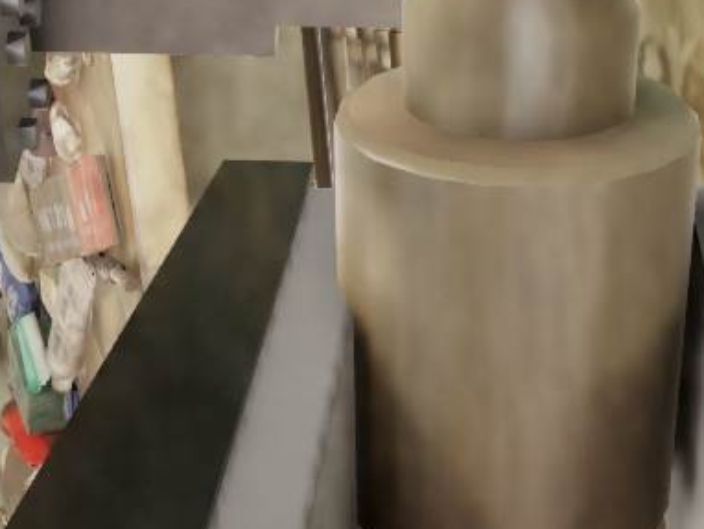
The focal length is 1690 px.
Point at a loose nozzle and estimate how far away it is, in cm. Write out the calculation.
Pixel: (491, 308)
Opposite edges: (334, 149), (699, 149)
Size in pixels = 699 − 334 = 365 px
Actual size ≈ 1.3 cm
Distance from the camera = focal length × actual size ÷ size in pixels = 1690 × 1.3 ÷ 365 = 6.0 cm
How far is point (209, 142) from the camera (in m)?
1.161
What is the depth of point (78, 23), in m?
0.202
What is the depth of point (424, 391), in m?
0.063
